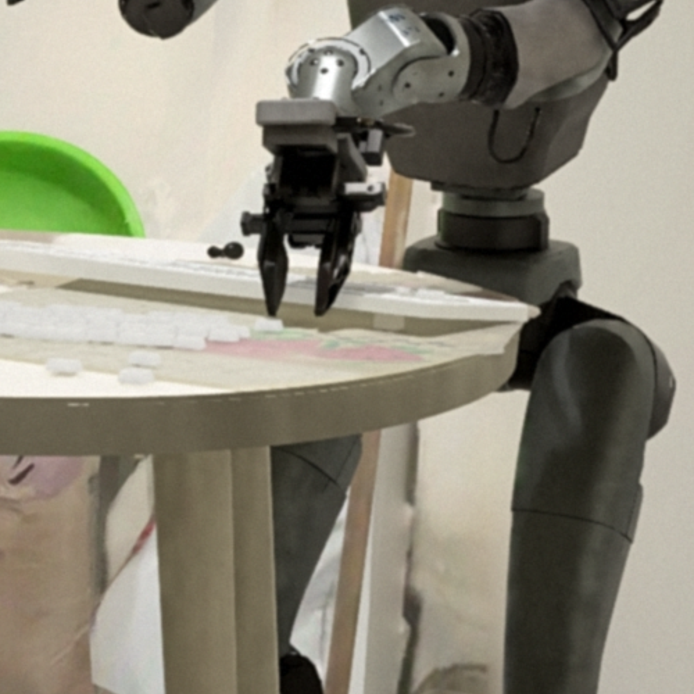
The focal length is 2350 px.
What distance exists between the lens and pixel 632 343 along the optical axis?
6.073ft

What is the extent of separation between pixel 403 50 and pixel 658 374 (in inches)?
17.73

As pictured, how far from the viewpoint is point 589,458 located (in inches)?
71.66

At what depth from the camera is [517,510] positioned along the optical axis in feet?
6.102

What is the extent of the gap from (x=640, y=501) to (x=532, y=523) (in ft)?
0.323

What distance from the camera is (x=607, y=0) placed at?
1643mm

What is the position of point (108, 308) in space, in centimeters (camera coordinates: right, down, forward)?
(-15.0, -2.4, 147.7)

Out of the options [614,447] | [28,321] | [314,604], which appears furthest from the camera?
[314,604]

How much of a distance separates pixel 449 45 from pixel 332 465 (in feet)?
1.560

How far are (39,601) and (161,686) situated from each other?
344 mm

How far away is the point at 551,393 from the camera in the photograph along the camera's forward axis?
6.070 feet

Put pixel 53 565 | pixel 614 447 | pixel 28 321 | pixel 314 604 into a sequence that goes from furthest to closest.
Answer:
pixel 53 565, pixel 314 604, pixel 614 447, pixel 28 321

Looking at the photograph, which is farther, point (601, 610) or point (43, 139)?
point (43, 139)

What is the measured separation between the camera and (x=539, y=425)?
184.6cm

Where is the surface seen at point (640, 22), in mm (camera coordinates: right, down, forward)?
(206, -227, 1659)

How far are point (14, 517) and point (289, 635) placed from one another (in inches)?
36.49

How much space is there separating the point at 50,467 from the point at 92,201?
351 mm

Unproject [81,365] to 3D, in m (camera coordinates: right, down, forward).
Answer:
(-0.145, 0.010, 1.280)

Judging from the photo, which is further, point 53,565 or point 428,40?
point 53,565

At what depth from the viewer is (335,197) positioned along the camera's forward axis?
1476mm

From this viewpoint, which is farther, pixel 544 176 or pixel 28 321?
pixel 544 176

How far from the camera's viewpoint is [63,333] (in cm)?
137.9

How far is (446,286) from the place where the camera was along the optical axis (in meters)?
1.718
